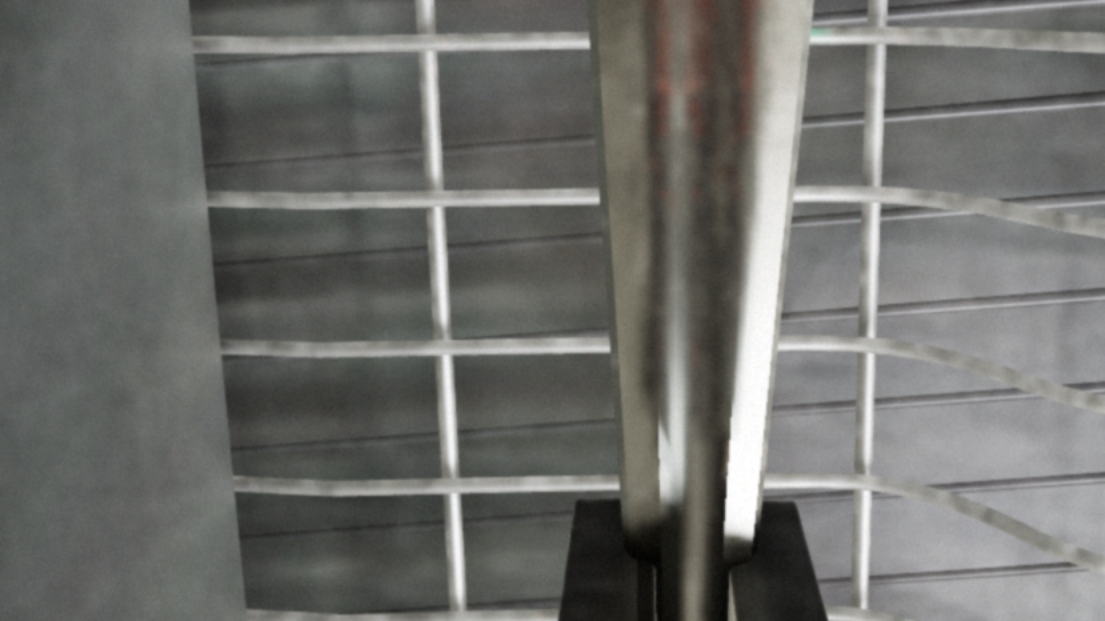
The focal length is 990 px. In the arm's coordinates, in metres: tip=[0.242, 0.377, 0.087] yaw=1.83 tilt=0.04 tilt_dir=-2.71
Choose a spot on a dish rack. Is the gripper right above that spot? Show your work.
Dish rack: at (860, 556)
Spot straight below the gripper: (664, 216)
Offset right in the image ≈ 0.042 m
Offset up in the image ≈ -0.065 m
Image right, in the arm's axes = (cos(yaw), sin(yaw)) = (cos(1.83), sin(1.83)) = (-0.256, 0.967)
Image up, in the arm's axes = (-sin(yaw), cos(yaw)) = (-0.967, -0.256)
Move = offset right × image right + offset up × image up = 0.042 × (-0.256, 0.967) + (-0.065) × (-0.967, -0.256) = (0.052, 0.057) m
Target = tip + move = (0.242, 0.377) + (0.052, 0.057) = (0.294, 0.434) m
Length of the move = √(0.052² + 0.057²) = 0.077 m
Lined up (within 0.02 m)? 0.077 ≥ 0.02, so no
